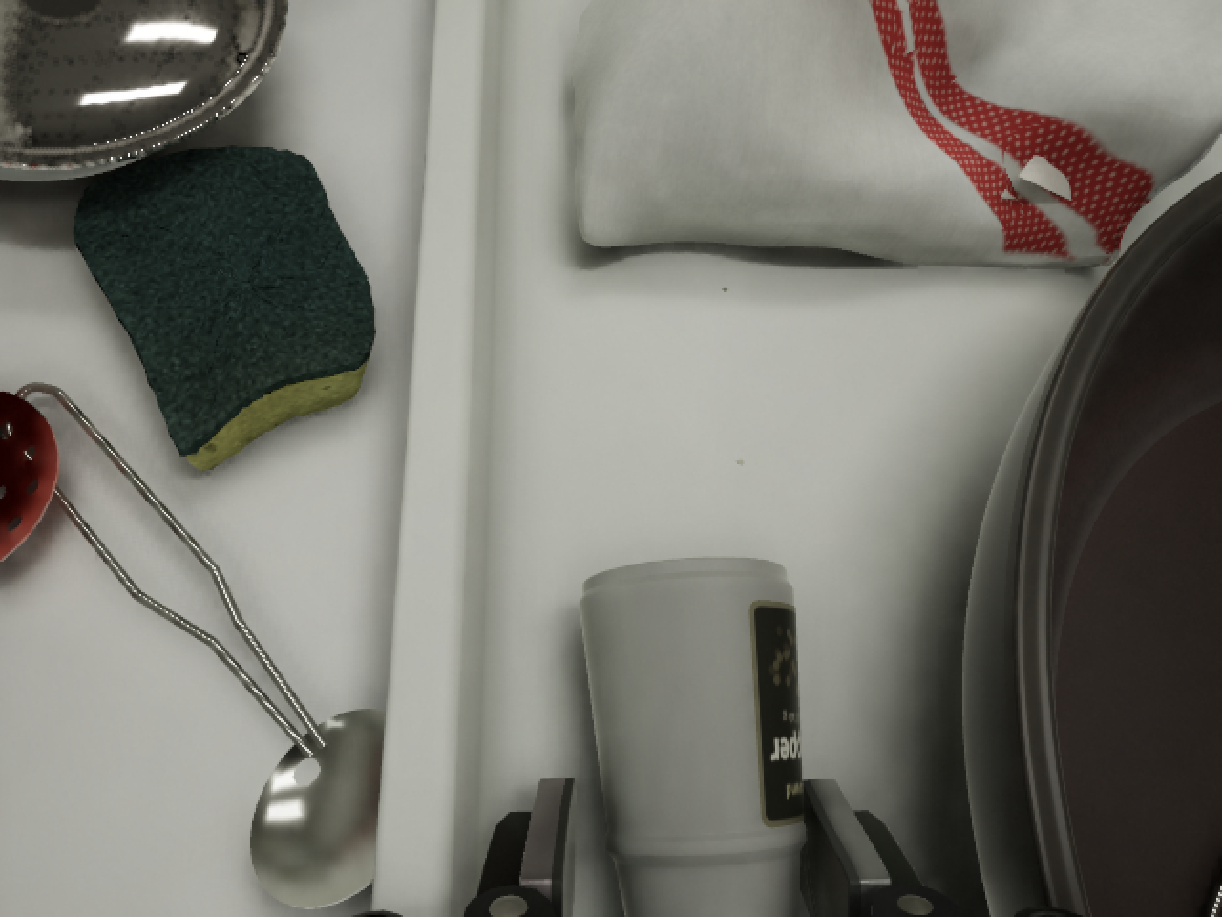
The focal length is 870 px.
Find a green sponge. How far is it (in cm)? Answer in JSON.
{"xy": [245, 310], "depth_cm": 19.2}
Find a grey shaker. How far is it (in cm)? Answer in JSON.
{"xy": [703, 755], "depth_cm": 14.7}
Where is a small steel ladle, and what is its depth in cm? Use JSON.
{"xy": [300, 826], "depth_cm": 16.9}
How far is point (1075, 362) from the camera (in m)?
0.165
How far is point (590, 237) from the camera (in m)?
0.210
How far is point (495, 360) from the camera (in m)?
0.205
